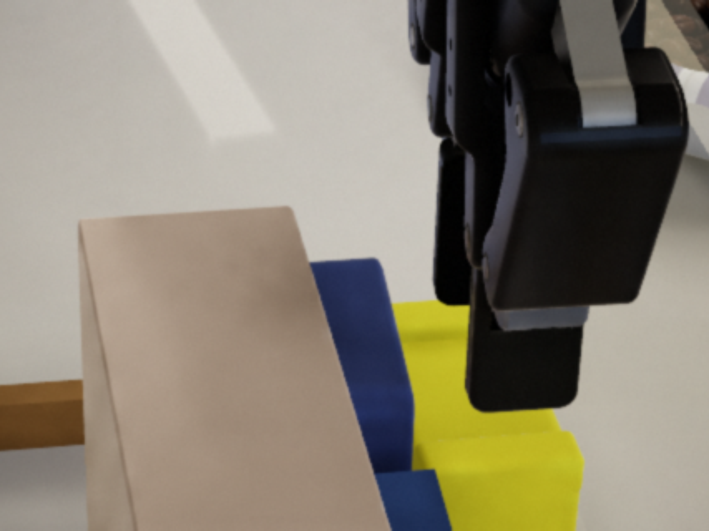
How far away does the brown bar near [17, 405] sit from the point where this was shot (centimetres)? 60.2 centimeters
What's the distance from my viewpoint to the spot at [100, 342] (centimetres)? 50.9 centimeters
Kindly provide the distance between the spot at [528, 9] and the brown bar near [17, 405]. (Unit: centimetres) 19.9 centimeters
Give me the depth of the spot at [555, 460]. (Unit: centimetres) 56.2 centimeters
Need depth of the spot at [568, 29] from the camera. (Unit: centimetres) 44.7 centimeters
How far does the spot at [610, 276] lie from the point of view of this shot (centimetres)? 47.3 centimeters
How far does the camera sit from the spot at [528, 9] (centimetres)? 45.2 centimeters
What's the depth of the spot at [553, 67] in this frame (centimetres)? 44.4 centimeters
